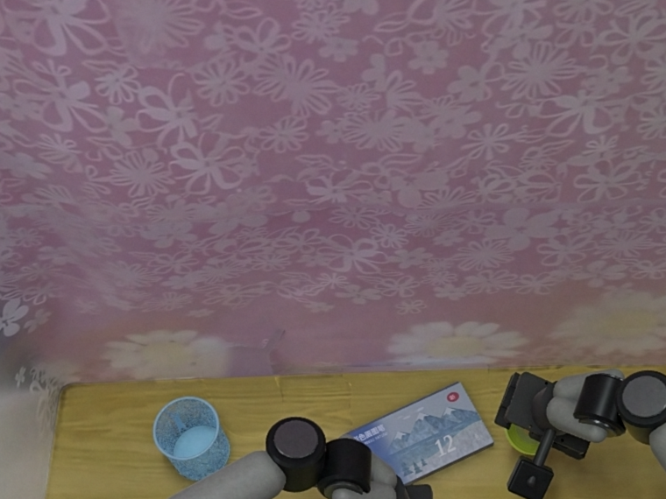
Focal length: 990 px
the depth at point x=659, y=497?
Somewhere near 1.32 metres.
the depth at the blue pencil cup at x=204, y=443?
Somewhere near 1.41 metres.
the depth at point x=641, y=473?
Somewhere near 1.33 metres.
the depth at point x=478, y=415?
Somewhere near 1.38 metres.
